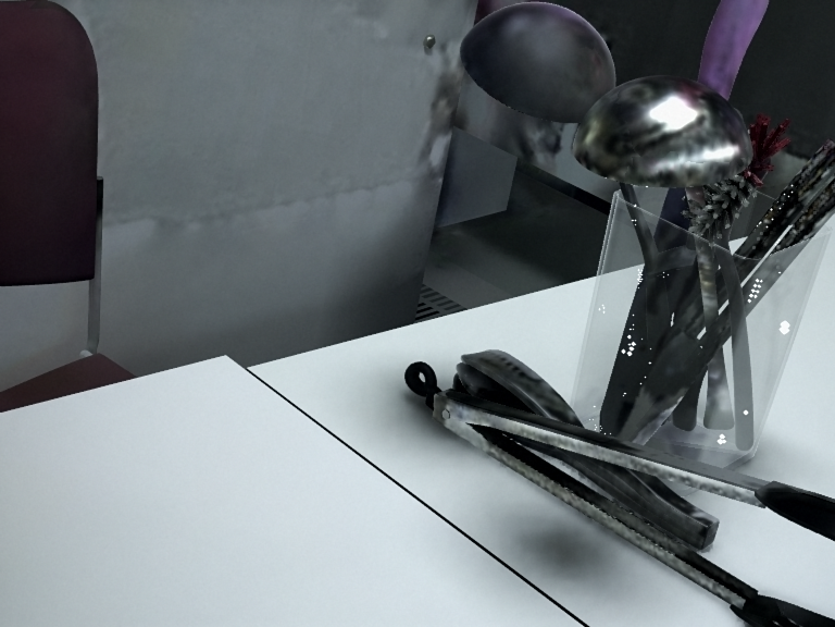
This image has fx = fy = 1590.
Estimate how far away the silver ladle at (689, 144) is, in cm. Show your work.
Physical span ≈ 8.0 cm
Edge pixels: (592, 105), (745, 168)
Span in pixels = √((745 - 592)² + (168 - 105)²) = 165 px
Depth = focal length · physical span / span in pixels = 1590 · 8.0 / 165 = 77.1 cm
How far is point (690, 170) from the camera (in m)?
0.749
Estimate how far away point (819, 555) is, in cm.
93.0
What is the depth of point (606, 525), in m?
0.906
